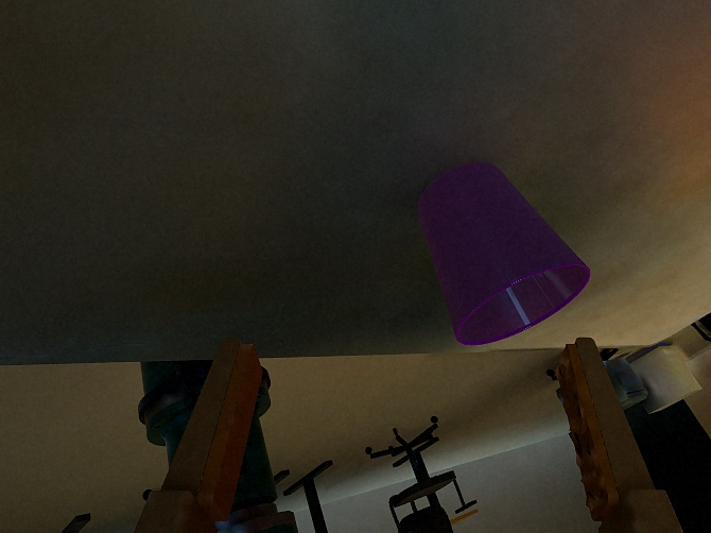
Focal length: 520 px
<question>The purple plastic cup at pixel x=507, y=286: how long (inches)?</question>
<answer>4 in</answer>
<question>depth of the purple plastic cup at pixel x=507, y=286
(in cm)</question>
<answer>24 cm</answer>
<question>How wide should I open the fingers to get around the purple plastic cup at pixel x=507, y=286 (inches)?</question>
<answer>3 in</answer>
